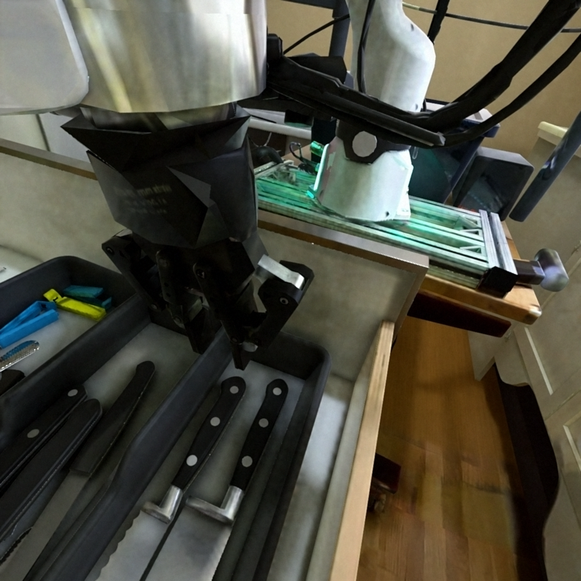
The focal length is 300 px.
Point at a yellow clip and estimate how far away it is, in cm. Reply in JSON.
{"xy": [74, 305], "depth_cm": 34.1}
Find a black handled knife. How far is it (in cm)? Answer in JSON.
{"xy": [61, 409], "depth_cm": 24.8}
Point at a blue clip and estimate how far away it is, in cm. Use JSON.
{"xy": [25, 319], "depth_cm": 31.5}
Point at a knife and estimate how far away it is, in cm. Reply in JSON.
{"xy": [8, 505], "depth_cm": 19.3}
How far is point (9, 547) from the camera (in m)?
0.190
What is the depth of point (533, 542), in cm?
83.6
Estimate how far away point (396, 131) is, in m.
0.133
